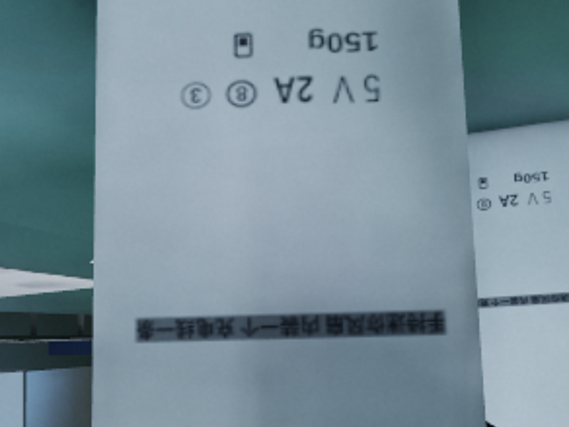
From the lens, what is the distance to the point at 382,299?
88 millimetres

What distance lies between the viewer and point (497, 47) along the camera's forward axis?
170 millimetres

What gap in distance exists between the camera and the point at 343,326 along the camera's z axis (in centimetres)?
8.7

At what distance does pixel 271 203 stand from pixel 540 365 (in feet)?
0.55

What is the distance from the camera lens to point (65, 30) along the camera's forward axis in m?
0.15

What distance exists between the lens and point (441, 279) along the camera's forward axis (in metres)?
0.09

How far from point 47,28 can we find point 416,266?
12.1 centimetres

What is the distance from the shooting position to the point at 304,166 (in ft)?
0.31

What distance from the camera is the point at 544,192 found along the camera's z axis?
0.22m

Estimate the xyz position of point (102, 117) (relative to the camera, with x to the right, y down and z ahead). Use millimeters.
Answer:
(-33, -16, 97)

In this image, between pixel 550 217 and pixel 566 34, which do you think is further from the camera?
pixel 550 217

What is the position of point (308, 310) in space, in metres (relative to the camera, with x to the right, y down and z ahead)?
(0.004, 0.018, 0.087)

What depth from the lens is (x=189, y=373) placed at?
85mm

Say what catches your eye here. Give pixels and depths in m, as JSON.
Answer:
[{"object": "white box", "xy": [273, 190], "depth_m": 0.093}]

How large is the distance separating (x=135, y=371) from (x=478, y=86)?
0.16 m

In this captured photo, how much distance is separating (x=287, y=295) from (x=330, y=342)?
0.036 ft

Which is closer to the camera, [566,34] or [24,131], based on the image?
[566,34]
